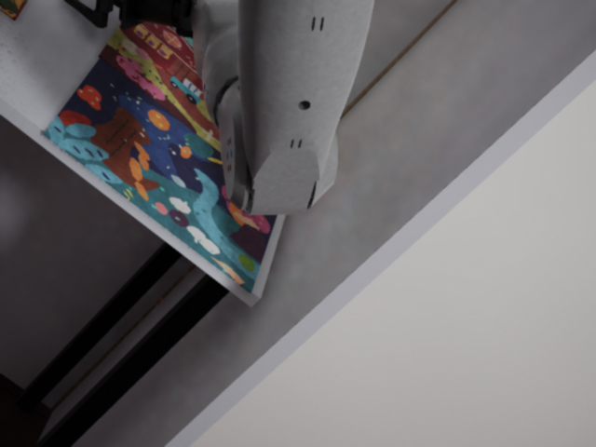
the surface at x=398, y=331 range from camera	6.5 ft
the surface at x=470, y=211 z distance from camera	6.1 ft
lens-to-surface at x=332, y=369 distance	6.7 ft
